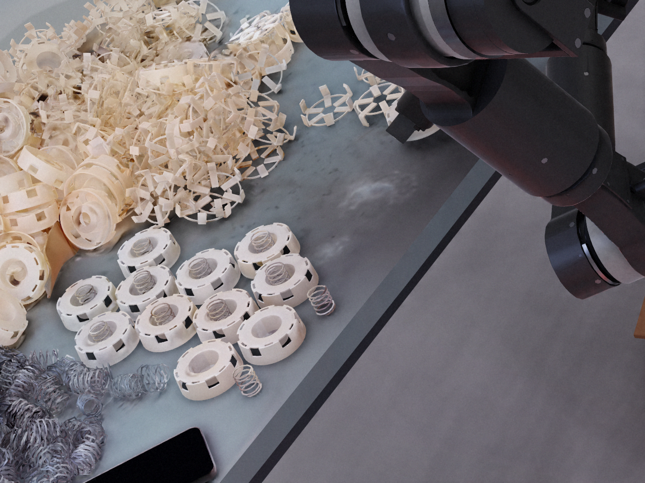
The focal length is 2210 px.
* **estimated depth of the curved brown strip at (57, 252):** 238 cm
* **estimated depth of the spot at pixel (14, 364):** 223 cm
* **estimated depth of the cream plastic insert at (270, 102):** 242 cm
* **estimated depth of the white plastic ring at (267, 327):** 215 cm
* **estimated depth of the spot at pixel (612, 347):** 300 cm
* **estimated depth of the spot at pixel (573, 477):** 283 cm
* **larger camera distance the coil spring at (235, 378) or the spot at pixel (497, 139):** the coil spring at (235, 378)
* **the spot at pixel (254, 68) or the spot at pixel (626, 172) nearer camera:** the spot at pixel (626, 172)
